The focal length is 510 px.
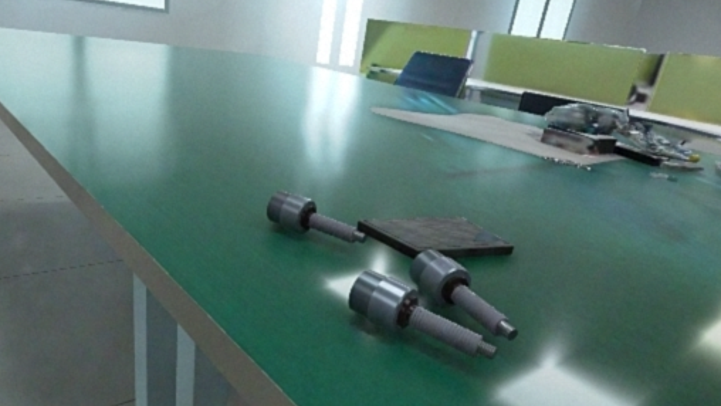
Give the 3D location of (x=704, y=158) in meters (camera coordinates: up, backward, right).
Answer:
(0.103, -1.434, 0.883)

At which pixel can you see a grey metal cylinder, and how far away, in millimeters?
(423, 274), 363 millimeters

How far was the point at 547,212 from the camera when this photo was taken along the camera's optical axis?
2.173 feet

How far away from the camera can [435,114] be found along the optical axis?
1.47m

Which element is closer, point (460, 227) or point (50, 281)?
point (460, 227)

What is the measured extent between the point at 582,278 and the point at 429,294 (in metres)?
0.18

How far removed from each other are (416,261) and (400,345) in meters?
0.08

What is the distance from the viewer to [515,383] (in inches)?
11.38

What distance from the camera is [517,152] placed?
1.07 metres

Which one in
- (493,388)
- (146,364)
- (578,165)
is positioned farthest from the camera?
(578,165)

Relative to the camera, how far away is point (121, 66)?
1.46 m

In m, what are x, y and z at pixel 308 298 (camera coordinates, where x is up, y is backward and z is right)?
(-0.067, -0.344, -0.037)

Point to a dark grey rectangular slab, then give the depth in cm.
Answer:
[476, 243], 47.6 cm

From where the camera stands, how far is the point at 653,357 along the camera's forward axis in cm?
34.8

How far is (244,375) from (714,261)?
533 mm

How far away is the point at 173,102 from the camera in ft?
3.32

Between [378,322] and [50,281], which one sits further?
[50,281]

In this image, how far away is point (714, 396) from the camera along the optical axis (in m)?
0.31

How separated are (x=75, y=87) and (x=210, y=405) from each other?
0.80m

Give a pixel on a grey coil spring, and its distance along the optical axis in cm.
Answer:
[469,305], 33.6 cm
